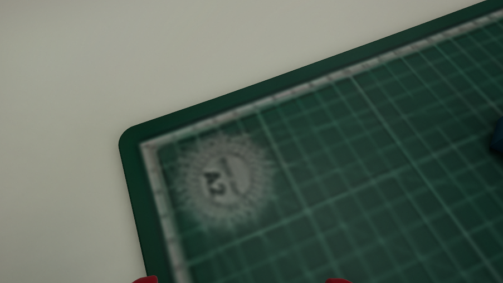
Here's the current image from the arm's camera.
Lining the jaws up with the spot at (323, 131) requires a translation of 33 mm right and 12 mm up.
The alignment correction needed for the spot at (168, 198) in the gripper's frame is 34 mm left and 11 mm down.
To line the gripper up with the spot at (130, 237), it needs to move 48 mm left.
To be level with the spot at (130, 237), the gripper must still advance 49 mm.
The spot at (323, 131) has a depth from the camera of 144 mm.
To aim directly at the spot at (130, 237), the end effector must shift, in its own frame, down.
